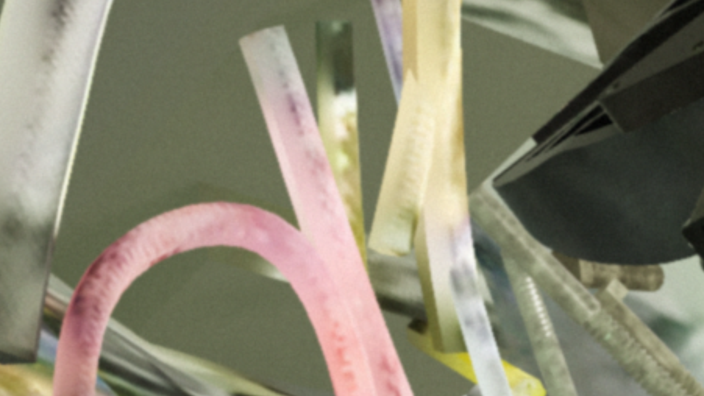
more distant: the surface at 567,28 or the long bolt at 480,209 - the long bolt at 480,209
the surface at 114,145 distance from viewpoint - 55.1 cm
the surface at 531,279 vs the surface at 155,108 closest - the surface at 155,108
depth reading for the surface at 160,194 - 55.2 cm
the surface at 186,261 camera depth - 54.7 cm
